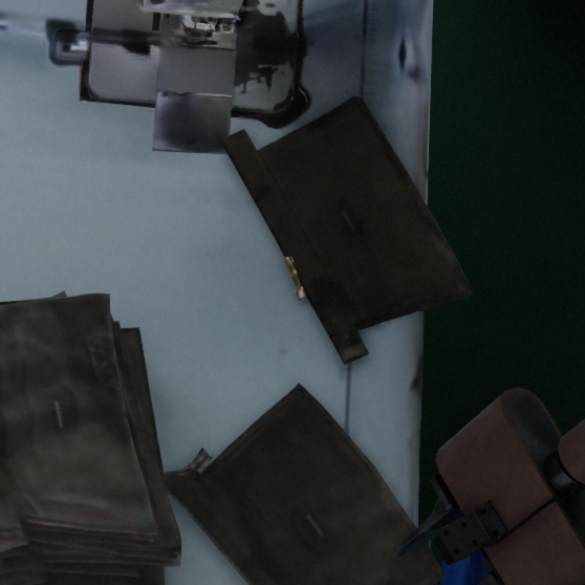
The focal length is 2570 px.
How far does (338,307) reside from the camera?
211.5cm

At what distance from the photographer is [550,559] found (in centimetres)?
185.5

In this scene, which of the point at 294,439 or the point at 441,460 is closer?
the point at 441,460

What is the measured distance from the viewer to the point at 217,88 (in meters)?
2.19

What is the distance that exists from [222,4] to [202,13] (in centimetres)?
2.7

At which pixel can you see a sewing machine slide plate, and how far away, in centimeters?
(173,124), 217.3 centimeters

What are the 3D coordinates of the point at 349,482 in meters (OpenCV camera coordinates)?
(0.046, 0.153, 2.059)

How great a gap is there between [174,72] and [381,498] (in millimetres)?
414

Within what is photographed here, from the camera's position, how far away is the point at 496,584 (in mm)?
1898

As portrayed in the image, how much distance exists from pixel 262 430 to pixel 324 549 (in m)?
0.11

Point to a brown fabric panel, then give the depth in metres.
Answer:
(337, 522), 2.047 metres

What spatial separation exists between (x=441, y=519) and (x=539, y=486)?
4.51 inches

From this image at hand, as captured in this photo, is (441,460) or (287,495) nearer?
(441,460)

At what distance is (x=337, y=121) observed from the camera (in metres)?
2.18

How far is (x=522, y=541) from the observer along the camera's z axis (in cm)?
187.0

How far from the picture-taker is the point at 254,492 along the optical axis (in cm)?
205.1

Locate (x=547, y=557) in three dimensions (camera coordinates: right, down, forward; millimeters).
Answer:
(185, 192, 1856)

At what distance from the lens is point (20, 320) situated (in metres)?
1.96

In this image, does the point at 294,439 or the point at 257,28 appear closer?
the point at 294,439
